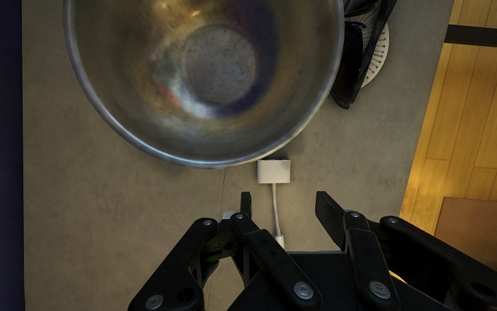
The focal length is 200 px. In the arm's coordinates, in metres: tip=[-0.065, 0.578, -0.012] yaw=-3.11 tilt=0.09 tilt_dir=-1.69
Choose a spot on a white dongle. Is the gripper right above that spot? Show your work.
White dongle: pixel (270, 168)
Where the gripper would land: (271, 181)
Offset right in the image ≈ -0.002 m
Offset up in the image ≈ 0.015 m
Image right, in the arm's axes = (cos(yaw), sin(yaw)) = (cos(-3.11), sin(-3.11)) = (-1.000, -0.032)
Image up, in the arm's axes = (-sin(yaw), cos(yaw)) = (0.032, -1.000)
Move = offset right × image right + offset up × image up = -0.002 × (-1.000, -0.032) + 0.015 × (0.032, -1.000) = (0.002, -0.015) m
Goal = tip + move = (-0.065, 0.578) + (0.002, -0.015) = (-0.063, 0.563) m
Length of the move = √(0.002² + (-0.015)²) = 0.015 m
Lined up (within 0.02 m)? 0.015 < 0.02, so yes
